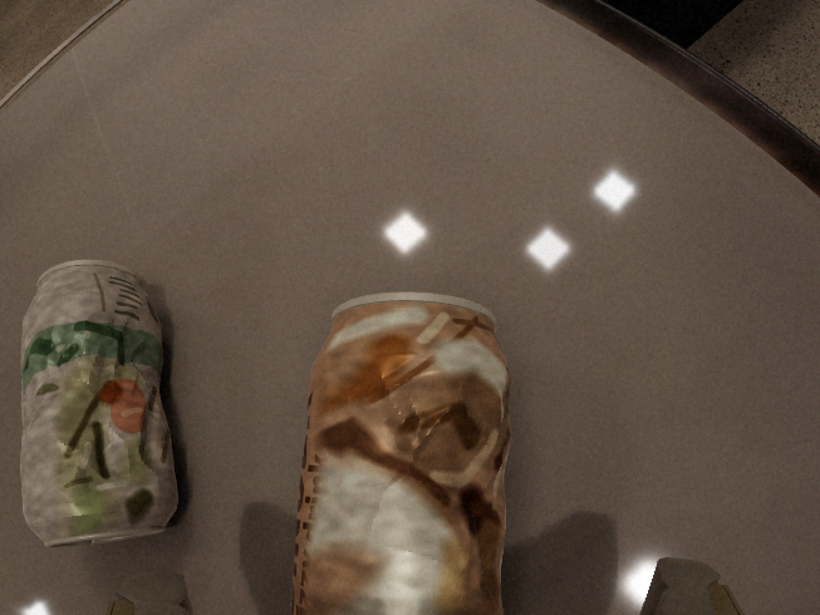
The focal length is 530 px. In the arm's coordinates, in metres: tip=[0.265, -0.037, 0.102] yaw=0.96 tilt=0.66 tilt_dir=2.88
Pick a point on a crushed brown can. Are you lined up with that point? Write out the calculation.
Crushed brown can: pixel (426, 408)
Spot straight below the gripper: (431, 581)
Error right in the image ≈ -0.001 m
Error up in the image ≈ 0.045 m
Image right, in the arm's axes = (cos(yaw), sin(yaw)) = (cos(0.96), sin(0.96)) = (0.574, 0.819)
Image up, in the arm's axes = (-sin(yaw), cos(yaw)) = (-0.819, 0.574)
Move = error right × image right + error up × image up = -0.001 × (0.574, 0.819) + 0.045 × (-0.819, 0.574) = (-0.037, 0.025) m
Goal = tip + move = (0.265, -0.037) + (-0.037, 0.025) = (0.228, -0.012) m
Length of the move = √((-0.037)² + 0.025²) = 0.045 m
Lined up (within 0.02 m)? 0.045 ≥ 0.02, so no
